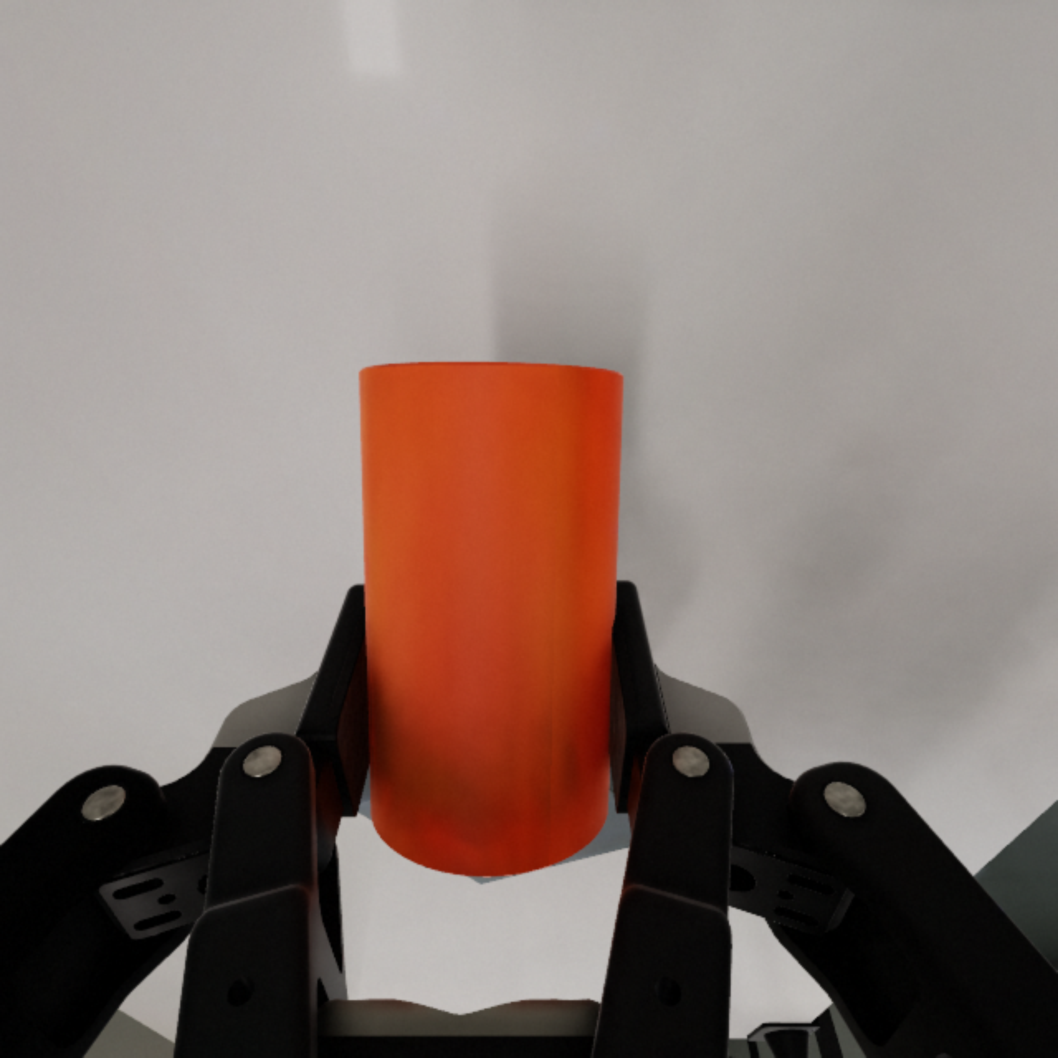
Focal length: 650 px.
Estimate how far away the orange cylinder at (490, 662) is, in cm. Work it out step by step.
True size ≈ 7.9 cm
Edge pixels: (490, 362), (490, 875)
Size in pixels = 875 − 362 = 513 px
Distance from the camera = focal length × true size / size in pixels = 650 × 7.9 / 513 = 10.0 cm
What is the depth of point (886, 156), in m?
0.17
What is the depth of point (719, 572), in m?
0.27
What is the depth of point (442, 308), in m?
0.20
